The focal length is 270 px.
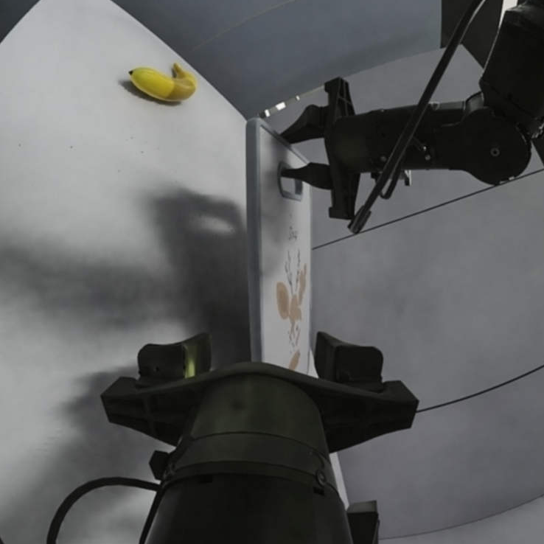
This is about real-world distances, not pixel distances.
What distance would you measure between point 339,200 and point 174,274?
0.178 m

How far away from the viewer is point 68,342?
0.468ft

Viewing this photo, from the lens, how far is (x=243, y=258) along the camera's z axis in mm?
410

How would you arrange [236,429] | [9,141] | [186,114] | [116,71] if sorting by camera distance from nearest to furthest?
[236,429] → [9,141] → [116,71] → [186,114]

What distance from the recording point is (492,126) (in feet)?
0.373

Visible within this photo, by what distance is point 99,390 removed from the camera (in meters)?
0.151

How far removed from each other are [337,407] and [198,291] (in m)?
0.217

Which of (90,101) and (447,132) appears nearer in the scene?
(447,132)

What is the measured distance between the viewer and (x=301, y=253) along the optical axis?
37.1 centimetres

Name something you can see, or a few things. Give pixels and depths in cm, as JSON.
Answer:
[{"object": "white cutting board", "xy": [269, 279], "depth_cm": 25.5}, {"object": "yellow banana", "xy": [172, 93], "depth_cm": 30.6}]

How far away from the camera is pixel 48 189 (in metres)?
0.151

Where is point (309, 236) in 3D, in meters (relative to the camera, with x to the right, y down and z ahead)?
(0.059, -0.055, 0.420)

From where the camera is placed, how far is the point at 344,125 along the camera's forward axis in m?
0.209

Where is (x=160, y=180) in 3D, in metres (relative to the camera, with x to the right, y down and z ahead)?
(-0.128, -0.105, 0.282)

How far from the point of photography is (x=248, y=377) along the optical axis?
9.7cm

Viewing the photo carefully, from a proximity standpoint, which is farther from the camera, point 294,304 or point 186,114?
point 186,114

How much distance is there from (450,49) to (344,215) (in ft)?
0.588

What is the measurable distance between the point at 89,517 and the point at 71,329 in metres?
0.132
